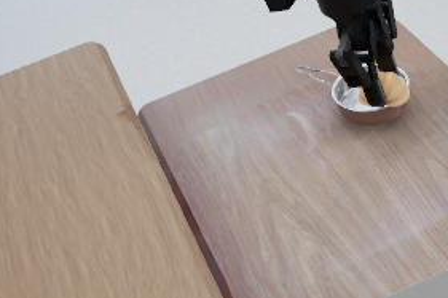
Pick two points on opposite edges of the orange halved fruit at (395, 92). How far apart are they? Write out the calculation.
Real size: about 4.1 cm
Endpoints: (390, 72), (399, 105)
Size in pixels = sqrt((399 - 390)^2 + (105 - 72)^2) = 34 px
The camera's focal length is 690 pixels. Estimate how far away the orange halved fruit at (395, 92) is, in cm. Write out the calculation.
Depth = focal length * real size / size in pixels = 690 * 4.1 / 34 = 83.2 cm
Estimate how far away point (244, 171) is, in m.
0.864
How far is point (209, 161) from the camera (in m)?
0.887
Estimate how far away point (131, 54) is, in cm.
228.2
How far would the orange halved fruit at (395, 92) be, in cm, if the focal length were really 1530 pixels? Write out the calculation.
Depth = focal length * real size / size in pixels = 1530 * 4.1 / 34 = 184.5 cm
